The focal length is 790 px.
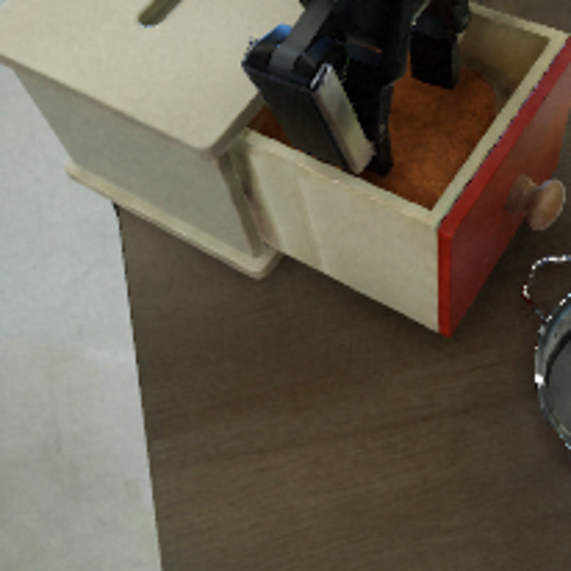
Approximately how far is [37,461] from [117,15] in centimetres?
91.7

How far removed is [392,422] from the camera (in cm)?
36.0

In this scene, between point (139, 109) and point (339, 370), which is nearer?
point (139, 109)

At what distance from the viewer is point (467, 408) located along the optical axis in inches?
14.04

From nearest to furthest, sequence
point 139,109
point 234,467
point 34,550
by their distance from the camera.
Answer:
point 139,109 < point 234,467 < point 34,550

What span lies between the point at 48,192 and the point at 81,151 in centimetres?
103.9

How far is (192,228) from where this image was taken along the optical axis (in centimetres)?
42.5

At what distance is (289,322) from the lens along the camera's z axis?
396 millimetres

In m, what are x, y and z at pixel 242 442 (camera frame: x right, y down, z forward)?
(-0.020, 0.072, 0.369)

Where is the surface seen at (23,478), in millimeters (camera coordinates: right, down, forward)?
(-371, 273, 1145)

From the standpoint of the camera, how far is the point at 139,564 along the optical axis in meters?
1.053

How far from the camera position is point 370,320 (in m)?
0.388

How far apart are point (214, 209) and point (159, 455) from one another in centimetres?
11.9

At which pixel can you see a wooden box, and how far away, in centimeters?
(162, 106), 33.2 centimeters

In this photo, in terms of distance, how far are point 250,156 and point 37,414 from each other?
37.62 inches

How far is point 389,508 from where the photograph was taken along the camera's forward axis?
34.1 centimetres

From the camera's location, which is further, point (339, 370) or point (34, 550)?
point (34, 550)

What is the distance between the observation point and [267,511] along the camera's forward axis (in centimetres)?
35.0
